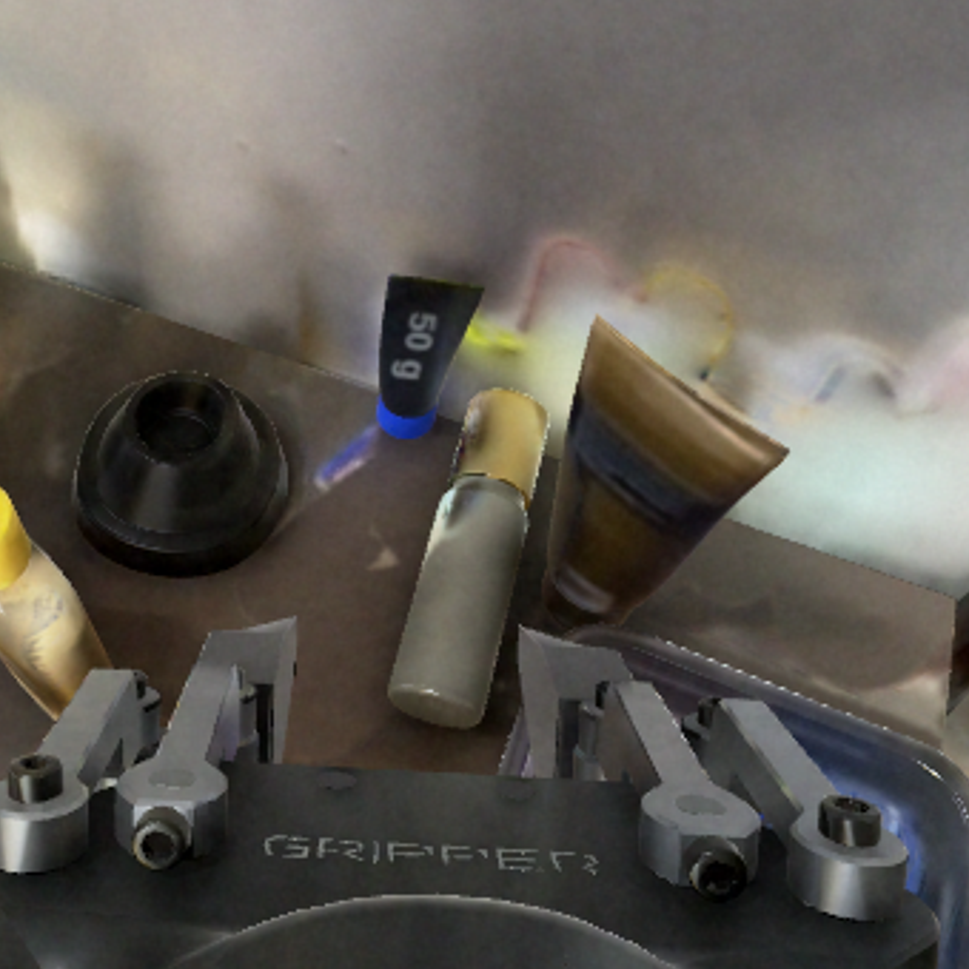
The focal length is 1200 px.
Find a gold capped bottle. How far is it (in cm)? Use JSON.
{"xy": [471, 568], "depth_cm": 39.8}
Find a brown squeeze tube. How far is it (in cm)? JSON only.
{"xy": [614, 522], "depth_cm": 35.4}
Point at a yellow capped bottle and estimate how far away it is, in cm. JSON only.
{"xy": [52, 614], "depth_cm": 32.7}
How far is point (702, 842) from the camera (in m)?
0.111
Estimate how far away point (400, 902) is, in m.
0.087
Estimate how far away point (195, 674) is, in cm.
15.0
